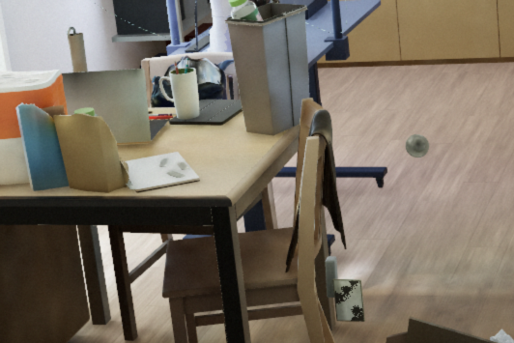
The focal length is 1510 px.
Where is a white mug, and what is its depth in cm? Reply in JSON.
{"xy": [187, 95], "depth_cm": 481.9}
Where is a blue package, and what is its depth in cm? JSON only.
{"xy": [43, 133], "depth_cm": 427.4}
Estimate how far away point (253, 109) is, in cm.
462.9
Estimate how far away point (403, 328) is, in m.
5.069
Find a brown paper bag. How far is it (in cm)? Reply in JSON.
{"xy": [101, 157], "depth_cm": 421.2}
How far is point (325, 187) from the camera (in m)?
4.443
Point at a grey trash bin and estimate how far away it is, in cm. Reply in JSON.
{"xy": [272, 89], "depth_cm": 457.9}
